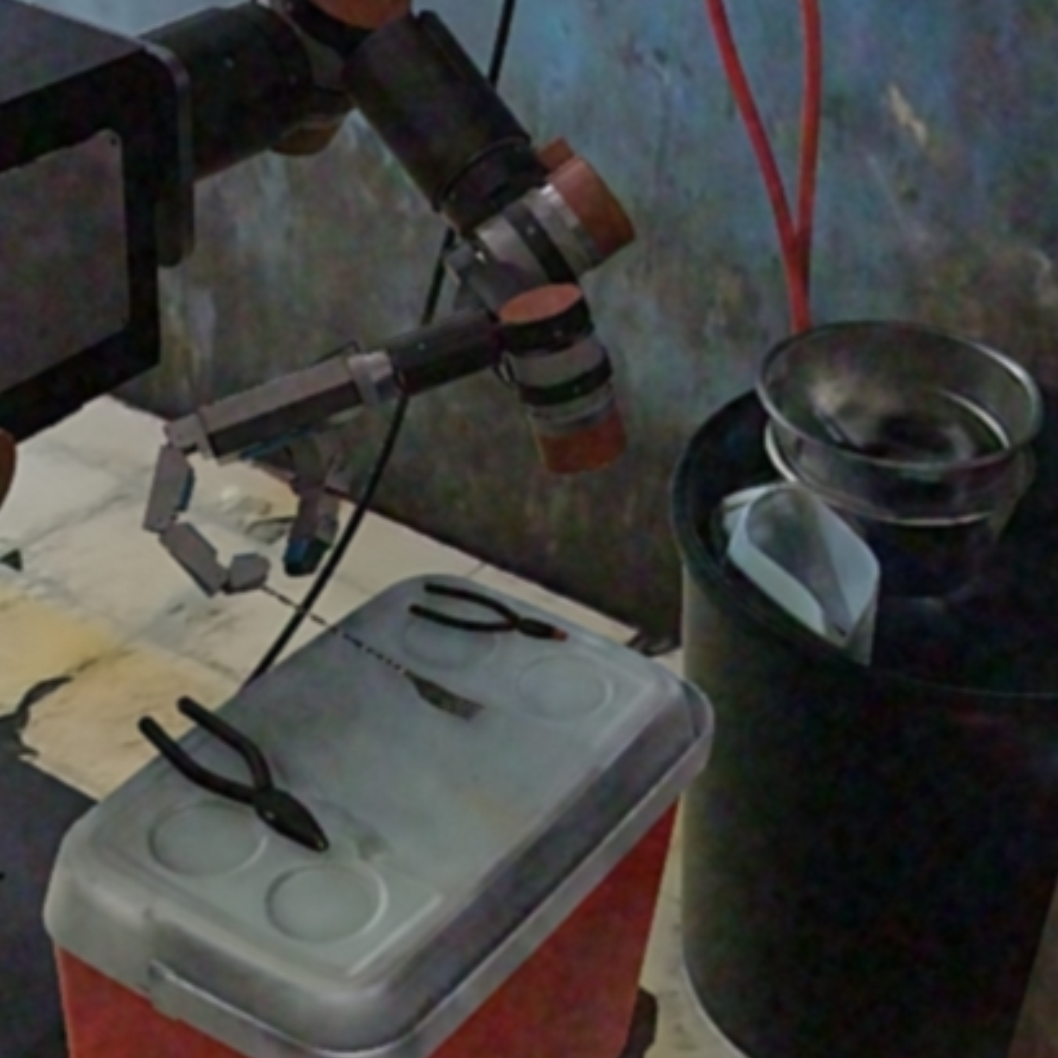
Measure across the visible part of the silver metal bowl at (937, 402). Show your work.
True size: about 30.1 cm
Edges: (755, 389), (1026, 443)
Size in pixels = sqrt((1026 - 755)^2 + (443 - 389)^2) = 276 px
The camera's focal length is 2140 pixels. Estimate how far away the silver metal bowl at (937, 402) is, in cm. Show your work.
Distance from the camera = focal length * true size / size in pixels = 2140 * 30.1 / 276 = 233.4 cm
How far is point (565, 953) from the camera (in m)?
1.534
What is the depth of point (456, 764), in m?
1.494
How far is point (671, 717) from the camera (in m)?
1.563
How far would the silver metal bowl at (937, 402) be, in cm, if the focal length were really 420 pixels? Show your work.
Distance from the camera = focal length * true size / size in pixels = 420 * 30.1 / 276 = 45.8 cm
